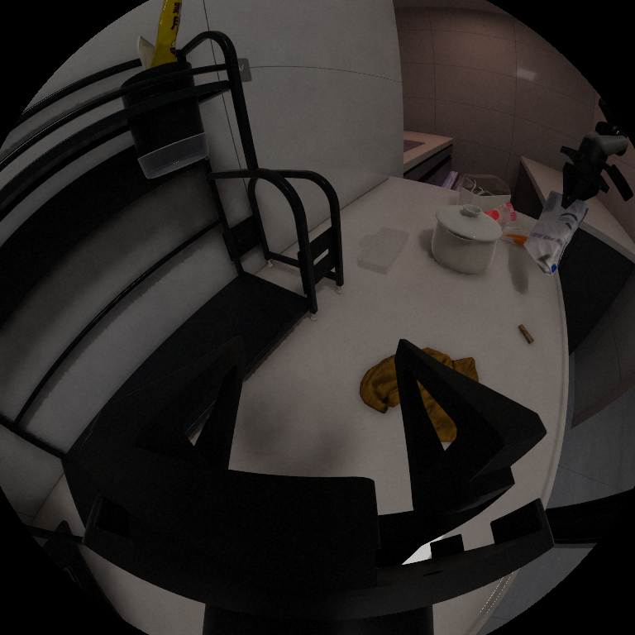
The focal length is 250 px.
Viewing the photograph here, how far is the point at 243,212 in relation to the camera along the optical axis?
1.309 feet

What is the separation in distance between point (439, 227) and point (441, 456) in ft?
1.45

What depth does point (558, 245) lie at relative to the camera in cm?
26.0

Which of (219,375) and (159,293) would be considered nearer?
(219,375)

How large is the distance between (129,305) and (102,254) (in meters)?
0.09

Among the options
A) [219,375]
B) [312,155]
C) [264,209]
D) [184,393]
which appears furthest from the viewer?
[312,155]

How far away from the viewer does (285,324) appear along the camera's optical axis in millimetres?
337

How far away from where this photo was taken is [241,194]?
14.84 inches

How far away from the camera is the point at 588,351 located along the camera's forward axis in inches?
32.69

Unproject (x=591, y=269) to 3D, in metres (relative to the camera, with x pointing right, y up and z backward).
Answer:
(1.322, 0.233, -0.644)

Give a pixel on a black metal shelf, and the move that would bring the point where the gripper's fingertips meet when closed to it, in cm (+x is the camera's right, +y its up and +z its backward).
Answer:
(126, 182), offset (-23.2, 17.8, -8.5)

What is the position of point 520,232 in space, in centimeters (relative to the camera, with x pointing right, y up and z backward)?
(52.4, 21.9, -46.2)

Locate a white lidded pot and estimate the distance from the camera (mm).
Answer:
(489, 231), 345 mm

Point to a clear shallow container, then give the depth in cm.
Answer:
(379,249), 48.7 cm

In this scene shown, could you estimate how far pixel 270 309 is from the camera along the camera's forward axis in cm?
36.0

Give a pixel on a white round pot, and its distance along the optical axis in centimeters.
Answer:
(456, 251), 38.7 centimeters

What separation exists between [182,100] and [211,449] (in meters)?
0.28

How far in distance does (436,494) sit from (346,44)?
31.35 inches

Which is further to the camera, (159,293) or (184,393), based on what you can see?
(159,293)

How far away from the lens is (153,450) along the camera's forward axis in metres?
0.04

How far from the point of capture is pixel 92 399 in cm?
26.5
